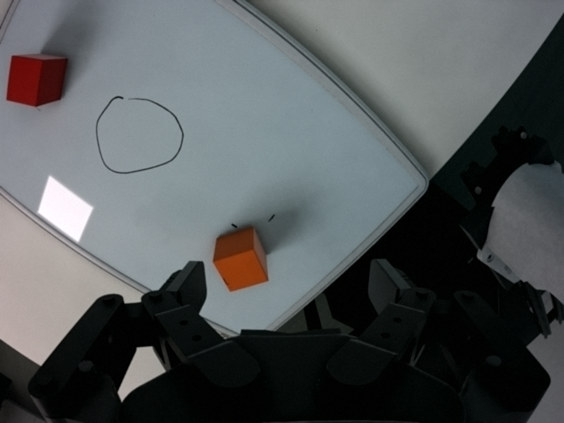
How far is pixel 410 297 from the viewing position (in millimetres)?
98

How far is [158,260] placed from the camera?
369 millimetres

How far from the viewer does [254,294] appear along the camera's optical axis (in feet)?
1.35

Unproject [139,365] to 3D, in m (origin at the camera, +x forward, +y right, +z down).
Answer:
(0.505, -0.296, 0.320)

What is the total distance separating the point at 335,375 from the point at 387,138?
31.2cm

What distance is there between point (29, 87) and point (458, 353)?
0.39m

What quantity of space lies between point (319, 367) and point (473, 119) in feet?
1.32

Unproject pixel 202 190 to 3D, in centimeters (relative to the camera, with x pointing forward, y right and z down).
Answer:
(33.0, -9.2, -2.4)

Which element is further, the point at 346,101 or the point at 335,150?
the point at 335,150

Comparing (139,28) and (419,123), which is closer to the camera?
(139,28)

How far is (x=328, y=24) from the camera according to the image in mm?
268

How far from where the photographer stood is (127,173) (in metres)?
0.31

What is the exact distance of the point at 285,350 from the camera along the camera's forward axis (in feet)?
0.25

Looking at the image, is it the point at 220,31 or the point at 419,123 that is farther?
the point at 419,123

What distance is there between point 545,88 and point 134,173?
1.81 m

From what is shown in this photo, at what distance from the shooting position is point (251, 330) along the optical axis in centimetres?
8.6

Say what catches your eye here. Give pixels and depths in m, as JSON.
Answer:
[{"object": "red cube", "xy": [34, 71], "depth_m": 0.194}, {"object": "orange cube", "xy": [235, 269], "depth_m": 0.323}]

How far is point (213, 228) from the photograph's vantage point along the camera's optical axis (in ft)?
1.16
